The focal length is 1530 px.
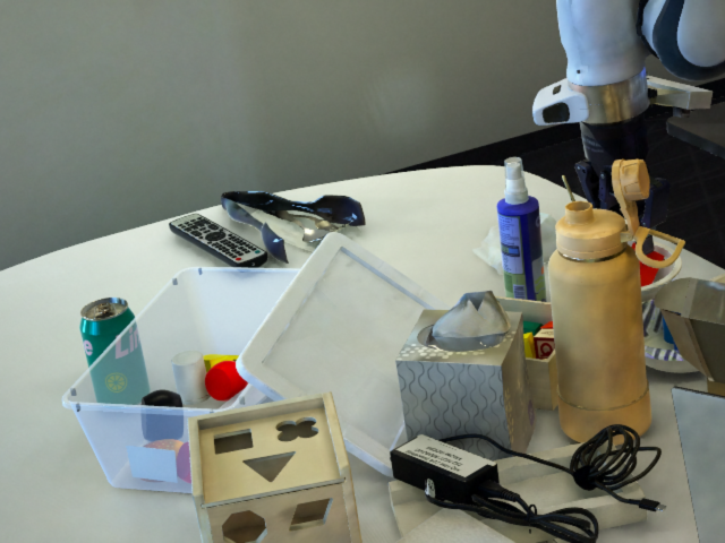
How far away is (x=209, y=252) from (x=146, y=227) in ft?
0.599

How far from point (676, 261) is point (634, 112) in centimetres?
20.3

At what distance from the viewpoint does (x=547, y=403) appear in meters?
1.639

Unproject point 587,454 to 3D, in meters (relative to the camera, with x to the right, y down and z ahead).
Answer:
(0.222, 0.181, 1.508)

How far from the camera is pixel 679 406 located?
1.221 metres

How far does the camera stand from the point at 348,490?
1339 millimetres

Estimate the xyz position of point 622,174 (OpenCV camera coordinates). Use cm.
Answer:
(24.7, -9.2, 145.0)

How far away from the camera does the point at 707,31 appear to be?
5.162 feet

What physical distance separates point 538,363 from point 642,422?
0.426 feet

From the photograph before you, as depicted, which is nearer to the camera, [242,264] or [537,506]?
[537,506]

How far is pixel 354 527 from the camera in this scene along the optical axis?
135.6 centimetres

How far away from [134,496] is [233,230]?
68.4 cm

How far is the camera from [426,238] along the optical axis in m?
2.098

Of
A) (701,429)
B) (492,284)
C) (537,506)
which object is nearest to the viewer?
(701,429)

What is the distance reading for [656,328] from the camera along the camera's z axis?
1757mm

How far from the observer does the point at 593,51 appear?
1663 mm

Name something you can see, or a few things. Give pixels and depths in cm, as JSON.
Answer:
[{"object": "tan water bottle", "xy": [594, 338], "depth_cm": 150.7}, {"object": "remote control", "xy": [203, 234], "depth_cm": 215.2}, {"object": "purple spray bottle", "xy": [527, 233], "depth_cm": 180.7}]

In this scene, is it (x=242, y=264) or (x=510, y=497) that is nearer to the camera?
(x=510, y=497)
